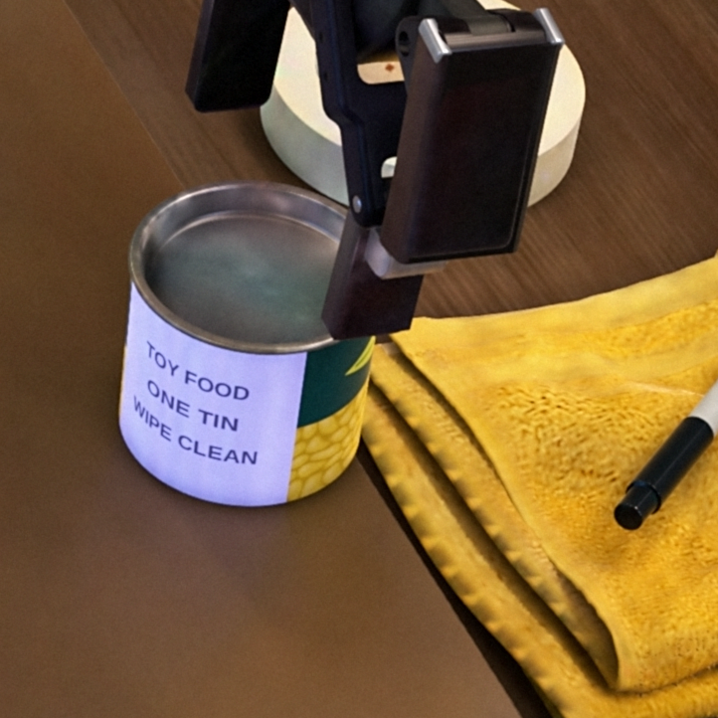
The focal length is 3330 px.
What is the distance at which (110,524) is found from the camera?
84.7 cm

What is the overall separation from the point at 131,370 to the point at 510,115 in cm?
15.5

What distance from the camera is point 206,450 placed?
2.772 ft

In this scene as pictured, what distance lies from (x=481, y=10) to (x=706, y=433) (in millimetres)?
324

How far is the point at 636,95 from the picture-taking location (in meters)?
1.228

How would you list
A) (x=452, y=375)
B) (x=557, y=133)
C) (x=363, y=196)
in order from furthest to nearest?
(x=557, y=133)
(x=452, y=375)
(x=363, y=196)

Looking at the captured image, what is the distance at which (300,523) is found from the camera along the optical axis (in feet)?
2.805

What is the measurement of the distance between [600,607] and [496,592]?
0.040 metres

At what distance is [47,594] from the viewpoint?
0.827 metres

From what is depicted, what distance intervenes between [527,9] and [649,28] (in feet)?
0.154

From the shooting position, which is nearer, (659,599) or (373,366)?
(659,599)

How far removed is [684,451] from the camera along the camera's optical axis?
1025mm

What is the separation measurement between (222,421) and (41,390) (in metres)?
0.067

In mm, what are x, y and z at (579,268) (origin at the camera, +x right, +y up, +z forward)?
(76, 31, 1150)

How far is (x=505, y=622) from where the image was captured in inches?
39.50

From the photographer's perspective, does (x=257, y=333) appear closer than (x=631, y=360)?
Yes

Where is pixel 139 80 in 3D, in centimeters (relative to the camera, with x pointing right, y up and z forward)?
(-7.9, 10.0, 119.7)

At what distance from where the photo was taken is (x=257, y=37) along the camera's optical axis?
0.853m

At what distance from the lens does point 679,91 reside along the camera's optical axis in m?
1.233

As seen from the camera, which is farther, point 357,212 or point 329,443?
point 329,443

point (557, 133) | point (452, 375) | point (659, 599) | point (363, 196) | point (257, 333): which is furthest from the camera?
point (557, 133)

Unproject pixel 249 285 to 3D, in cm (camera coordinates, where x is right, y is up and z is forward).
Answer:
(-2.8, 1.9, 84.8)
